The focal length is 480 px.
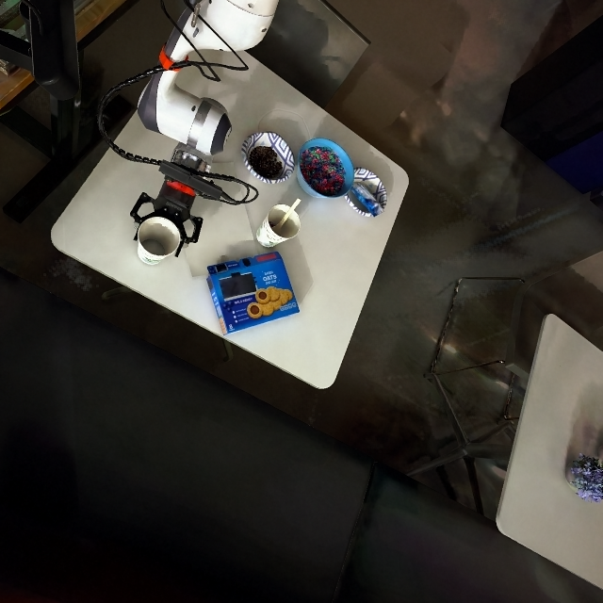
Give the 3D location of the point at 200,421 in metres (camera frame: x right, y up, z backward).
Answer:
(-0.283, -0.335, -1.338)

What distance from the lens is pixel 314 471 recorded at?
1455 millimetres

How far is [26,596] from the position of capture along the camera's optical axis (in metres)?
0.830

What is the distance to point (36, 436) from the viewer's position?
3.800ft

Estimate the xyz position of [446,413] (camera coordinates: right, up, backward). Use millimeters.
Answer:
(705, -544, -2336)

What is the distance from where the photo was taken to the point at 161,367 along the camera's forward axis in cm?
132.9

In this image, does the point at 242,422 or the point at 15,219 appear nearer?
the point at 242,422

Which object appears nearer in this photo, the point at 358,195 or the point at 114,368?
the point at 114,368

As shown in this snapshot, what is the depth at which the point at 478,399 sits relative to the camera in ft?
8.021

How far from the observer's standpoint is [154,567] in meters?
1.152

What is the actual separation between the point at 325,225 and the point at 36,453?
0.934m

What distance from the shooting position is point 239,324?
1137 millimetres

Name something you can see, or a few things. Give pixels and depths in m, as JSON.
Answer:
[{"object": "dark furniture", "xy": [578, 283], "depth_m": 2.079}, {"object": "patterned paper bowl", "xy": [271, 139], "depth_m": 1.307}, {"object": "blue bowl", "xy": [304, 186], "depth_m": 1.306}, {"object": "blue snack box", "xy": [250, 285], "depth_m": 1.168}, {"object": "purple potted plant", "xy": [586, 473], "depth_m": 1.472}, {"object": "paper coffee cup", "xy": [162, 245], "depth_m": 1.130}]

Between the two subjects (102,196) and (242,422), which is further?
(242,422)

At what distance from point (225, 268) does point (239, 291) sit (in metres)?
0.064

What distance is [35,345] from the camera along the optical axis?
3.945 ft

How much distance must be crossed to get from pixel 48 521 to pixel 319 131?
1.235 meters

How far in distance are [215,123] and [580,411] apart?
1521 mm
